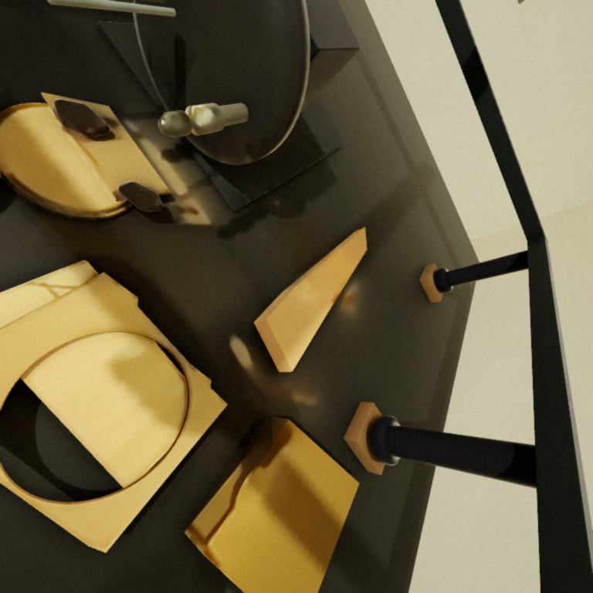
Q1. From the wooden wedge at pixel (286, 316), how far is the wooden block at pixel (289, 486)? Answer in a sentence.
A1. The straight-line distance between the wooden wedge at pixel (286, 316) and the wooden block at pixel (289, 486) is 13.2 centimeters.

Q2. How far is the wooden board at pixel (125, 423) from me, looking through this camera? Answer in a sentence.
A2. The camera depth at the wooden board at pixel (125, 423) is 15.8 centimeters.

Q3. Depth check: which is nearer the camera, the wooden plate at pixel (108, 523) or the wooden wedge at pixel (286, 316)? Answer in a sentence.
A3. Between the wooden wedge at pixel (286, 316) and the wooden plate at pixel (108, 523), the nearer to the camera turns out to be the wooden plate.

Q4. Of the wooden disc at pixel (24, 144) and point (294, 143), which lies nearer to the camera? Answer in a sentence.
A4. Of the wooden disc at pixel (24, 144) and point (294, 143), nearest the camera position is the wooden disc at pixel (24, 144).

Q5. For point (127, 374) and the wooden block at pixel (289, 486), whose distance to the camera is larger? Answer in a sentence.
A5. Of point (127, 374) and the wooden block at pixel (289, 486), the camera is farther from the wooden block at pixel (289, 486).

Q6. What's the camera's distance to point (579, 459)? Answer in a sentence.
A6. Point (579, 459) lies at roughly 17.9 centimeters from the camera.

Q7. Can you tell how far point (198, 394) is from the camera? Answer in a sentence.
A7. Measured from the camera, point (198, 394) is 18.5 centimeters away.

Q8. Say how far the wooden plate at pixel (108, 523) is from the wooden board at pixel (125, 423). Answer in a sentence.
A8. The distance separating the wooden plate at pixel (108, 523) and the wooden board at pixel (125, 423) is roughly 4.8 centimeters.

